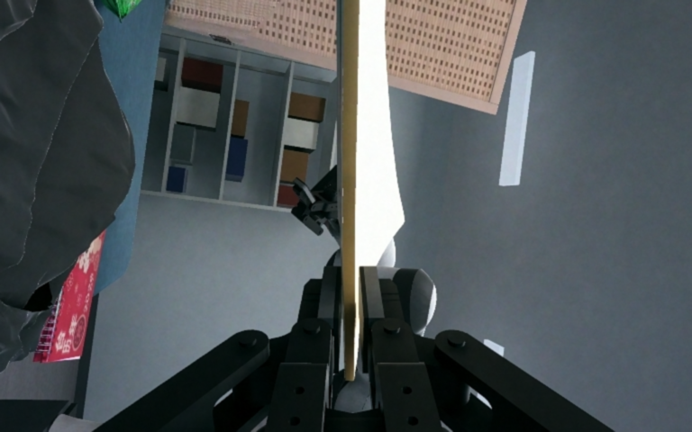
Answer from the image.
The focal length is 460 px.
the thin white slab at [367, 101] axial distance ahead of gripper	0.080 m
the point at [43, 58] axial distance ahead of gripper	0.235 m
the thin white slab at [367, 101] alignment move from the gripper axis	0.009 m to the right / 0.062 m up
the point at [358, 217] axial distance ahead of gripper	0.037 m
